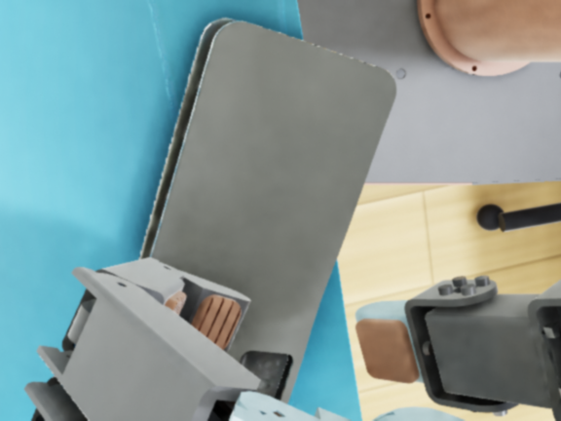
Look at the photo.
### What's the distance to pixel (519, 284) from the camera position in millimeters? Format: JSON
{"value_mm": 1140}

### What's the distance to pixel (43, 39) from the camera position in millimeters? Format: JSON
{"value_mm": 201}

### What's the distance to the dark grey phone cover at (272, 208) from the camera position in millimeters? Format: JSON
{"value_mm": 210}

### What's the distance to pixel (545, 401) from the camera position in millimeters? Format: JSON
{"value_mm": 138}

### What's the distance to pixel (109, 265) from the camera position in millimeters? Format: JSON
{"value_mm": 226}

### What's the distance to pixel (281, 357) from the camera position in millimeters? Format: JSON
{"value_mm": 234}

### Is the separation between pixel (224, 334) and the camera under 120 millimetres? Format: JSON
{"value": false}

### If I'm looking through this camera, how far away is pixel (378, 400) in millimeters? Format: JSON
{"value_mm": 1153}

